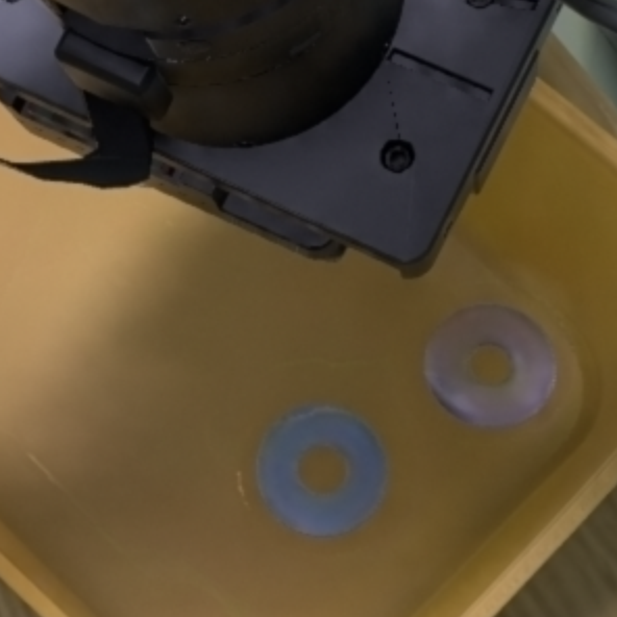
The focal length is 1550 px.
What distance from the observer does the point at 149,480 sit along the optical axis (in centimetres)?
37.6

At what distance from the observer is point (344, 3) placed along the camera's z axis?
0.229 meters

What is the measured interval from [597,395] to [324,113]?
0.149 meters

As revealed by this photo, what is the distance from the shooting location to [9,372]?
38.7 cm

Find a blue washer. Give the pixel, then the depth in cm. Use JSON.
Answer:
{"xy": [351, 507], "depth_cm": 37.2}

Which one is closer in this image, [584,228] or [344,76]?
[344,76]

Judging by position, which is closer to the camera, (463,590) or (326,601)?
(463,590)

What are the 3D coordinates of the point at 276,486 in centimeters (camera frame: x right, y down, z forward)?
(-0.8, 4.3, 37.4)

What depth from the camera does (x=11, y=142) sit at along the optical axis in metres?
0.414

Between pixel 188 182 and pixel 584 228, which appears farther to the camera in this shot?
pixel 584 228

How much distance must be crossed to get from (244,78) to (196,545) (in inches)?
6.48

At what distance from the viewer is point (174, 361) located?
38.9cm

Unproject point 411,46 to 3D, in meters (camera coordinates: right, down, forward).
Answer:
(0.017, -0.044, 0.267)

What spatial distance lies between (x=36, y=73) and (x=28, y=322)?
0.129m

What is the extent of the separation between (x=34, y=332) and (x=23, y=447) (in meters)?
0.031

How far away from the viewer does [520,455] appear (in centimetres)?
38.0

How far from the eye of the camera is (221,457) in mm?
379

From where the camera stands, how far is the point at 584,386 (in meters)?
0.387
